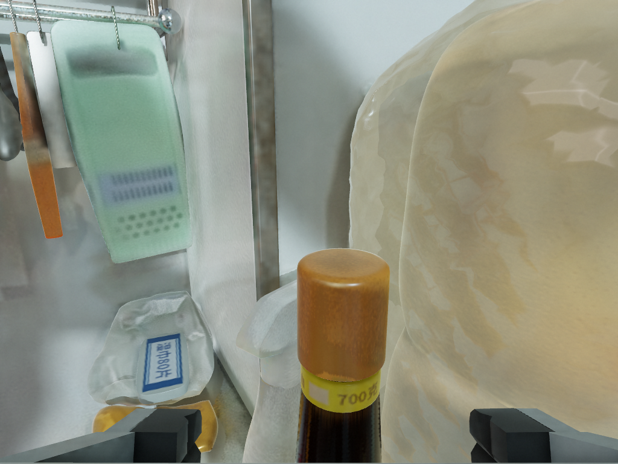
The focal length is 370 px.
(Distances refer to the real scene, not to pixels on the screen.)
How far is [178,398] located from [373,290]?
1.257 feet

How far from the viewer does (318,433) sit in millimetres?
135

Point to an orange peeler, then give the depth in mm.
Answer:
(37, 162), 384 mm

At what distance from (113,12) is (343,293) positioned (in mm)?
418

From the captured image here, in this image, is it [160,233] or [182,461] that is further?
[160,233]

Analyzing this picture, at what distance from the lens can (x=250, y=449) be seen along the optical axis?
25.4 cm

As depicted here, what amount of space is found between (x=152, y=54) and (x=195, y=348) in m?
0.356

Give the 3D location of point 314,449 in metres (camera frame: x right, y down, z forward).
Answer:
(0.002, 0.080, 0.138)

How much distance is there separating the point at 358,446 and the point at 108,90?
0.418 metres

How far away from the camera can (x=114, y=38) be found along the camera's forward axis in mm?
391

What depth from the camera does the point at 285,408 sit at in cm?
24.3

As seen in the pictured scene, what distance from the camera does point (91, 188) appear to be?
41.3cm

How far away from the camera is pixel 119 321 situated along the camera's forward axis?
1.753 ft

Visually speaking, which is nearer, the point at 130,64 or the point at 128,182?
the point at 130,64

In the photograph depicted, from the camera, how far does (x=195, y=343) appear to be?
49.8 centimetres

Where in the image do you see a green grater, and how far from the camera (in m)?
(114, 156), 0.417 m

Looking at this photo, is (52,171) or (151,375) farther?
(151,375)

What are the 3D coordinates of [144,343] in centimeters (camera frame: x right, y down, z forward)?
(-21.5, 14.6, 49.0)

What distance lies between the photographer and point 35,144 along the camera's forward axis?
38.0 centimetres

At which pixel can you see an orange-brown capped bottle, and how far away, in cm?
(358, 328), 12.0 cm

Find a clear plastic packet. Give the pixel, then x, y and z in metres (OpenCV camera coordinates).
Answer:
(134, 371), at (-0.212, 0.169, 0.455)
